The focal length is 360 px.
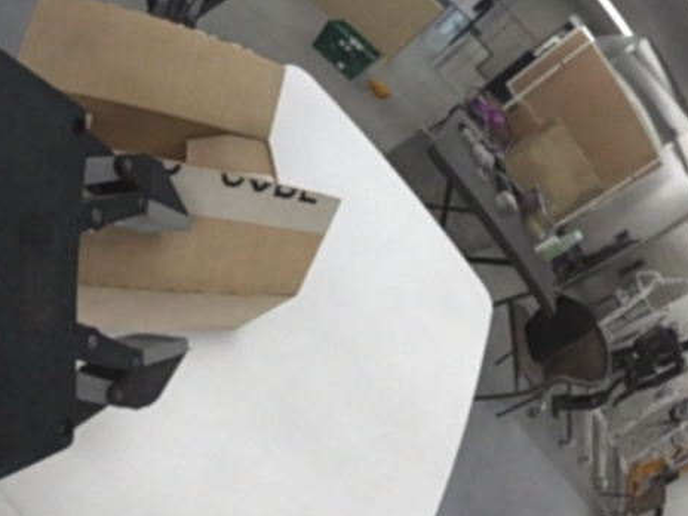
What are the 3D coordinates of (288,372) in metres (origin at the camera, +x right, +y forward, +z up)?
(-0.051, 0.326, -0.108)

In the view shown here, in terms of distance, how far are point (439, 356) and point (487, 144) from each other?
115.0 cm

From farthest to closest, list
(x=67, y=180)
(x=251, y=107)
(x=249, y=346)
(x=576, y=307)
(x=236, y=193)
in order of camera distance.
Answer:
(x=576, y=307)
(x=249, y=346)
(x=251, y=107)
(x=236, y=193)
(x=67, y=180)

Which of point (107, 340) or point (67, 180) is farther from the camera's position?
point (107, 340)

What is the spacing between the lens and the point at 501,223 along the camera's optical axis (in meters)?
1.131

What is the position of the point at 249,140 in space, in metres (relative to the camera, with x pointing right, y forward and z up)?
(-0.077, 0.282, 0.097)

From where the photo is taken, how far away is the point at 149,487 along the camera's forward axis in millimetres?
200

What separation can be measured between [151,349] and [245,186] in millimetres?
95

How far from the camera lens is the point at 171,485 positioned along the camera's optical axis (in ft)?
0.694

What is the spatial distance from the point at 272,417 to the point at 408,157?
67.22 inches

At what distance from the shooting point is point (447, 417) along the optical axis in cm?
44.3

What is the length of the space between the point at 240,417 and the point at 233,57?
295mm

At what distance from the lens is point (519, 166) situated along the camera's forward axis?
145.3cm

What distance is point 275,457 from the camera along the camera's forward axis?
27.7 cm

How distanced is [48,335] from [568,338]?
1.858m

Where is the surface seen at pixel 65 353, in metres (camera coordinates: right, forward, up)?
(-0.060, 0.061, -0.022)

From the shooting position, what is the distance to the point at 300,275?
9.15 inches

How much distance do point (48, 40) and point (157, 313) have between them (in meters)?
0.210

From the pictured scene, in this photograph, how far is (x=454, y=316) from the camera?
22.05 inches

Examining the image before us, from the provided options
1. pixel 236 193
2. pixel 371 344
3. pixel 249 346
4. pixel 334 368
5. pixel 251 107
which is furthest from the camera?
pixel 371 344

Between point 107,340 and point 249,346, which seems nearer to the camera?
point 107,340

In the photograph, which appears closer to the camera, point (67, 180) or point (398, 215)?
point (67, 180)

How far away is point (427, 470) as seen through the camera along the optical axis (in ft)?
1.244
